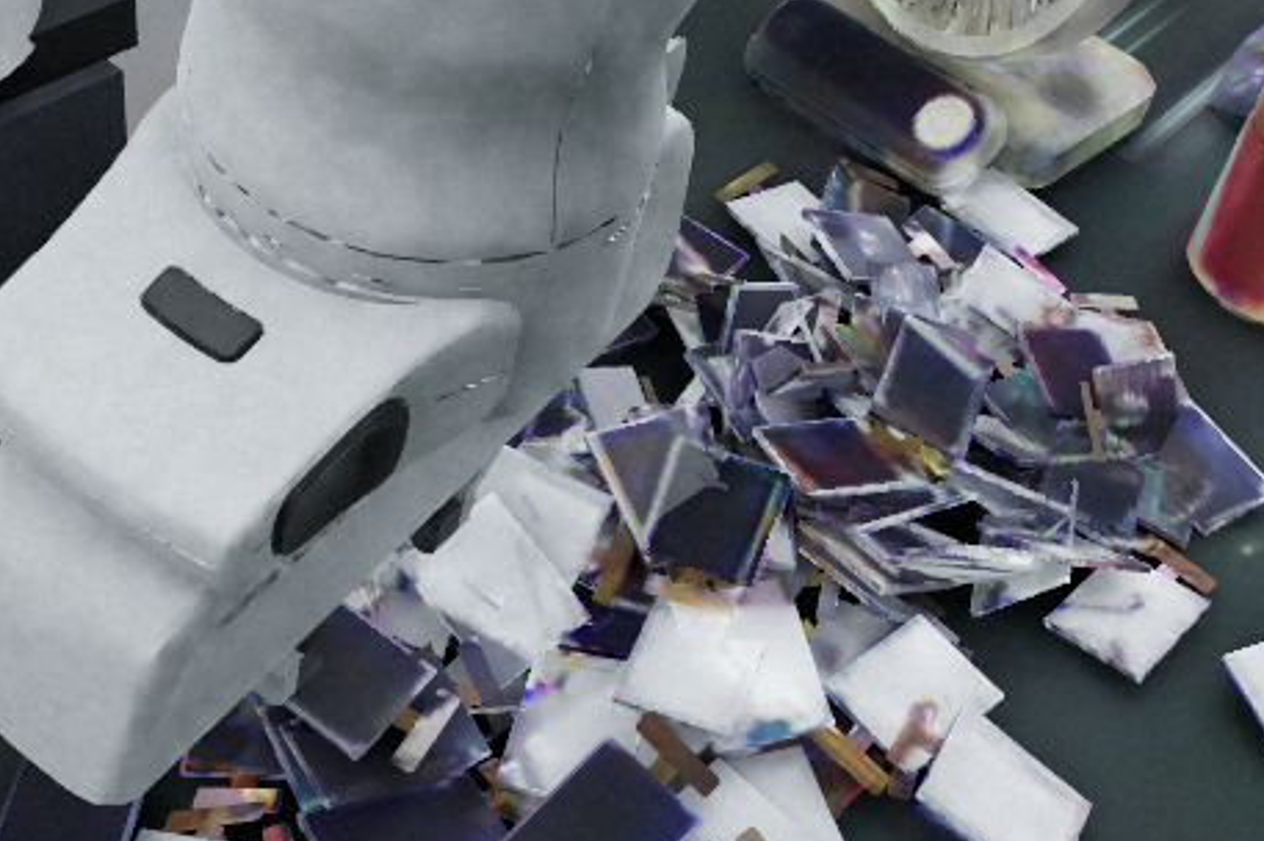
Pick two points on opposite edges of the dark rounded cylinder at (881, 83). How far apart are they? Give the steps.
Actual size ~ 4.5 cm
Endpoints: (845, 140), (905, 47)
Apparent size = sqrt((905 - 845)**2 + (140 - 47)**2) = 111 px
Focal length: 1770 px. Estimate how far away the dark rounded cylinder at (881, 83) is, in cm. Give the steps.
Distance = focal length * actual size / apparent size = 1770 * 4.5 / 111 = 71.8 cm
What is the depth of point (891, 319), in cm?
60.1
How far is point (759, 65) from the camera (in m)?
0.732
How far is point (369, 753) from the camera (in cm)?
46.5
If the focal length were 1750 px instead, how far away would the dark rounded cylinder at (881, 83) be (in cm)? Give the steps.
Distance = focal length * actual size / apparent size = 1750 * 4.5 / 111 = 70.9 cm
